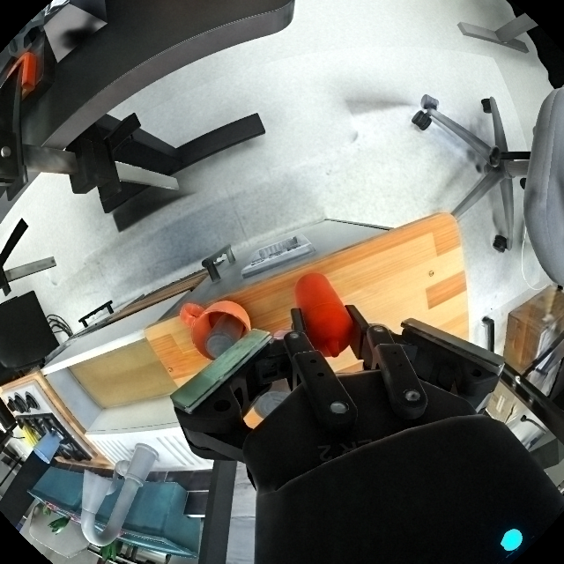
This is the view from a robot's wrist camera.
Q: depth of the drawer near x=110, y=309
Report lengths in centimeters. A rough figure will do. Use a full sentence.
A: Relative to the camera, the drawer near x=110, y=309 sits at a depth of 68 cm.
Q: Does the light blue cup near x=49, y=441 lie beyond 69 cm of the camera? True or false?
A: false
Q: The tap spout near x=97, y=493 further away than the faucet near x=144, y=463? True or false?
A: false
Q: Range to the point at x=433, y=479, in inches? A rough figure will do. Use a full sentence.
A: In camera coordinates, the point at x=433, y=479 has a depth of 1 in.
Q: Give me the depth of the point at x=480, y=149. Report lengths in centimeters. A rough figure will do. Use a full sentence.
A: The camera is separated from the point at x=480, y=149 by 59 cm.
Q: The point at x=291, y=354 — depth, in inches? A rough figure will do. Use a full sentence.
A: The point at x=291, y=354 sits 4 in from the camera.
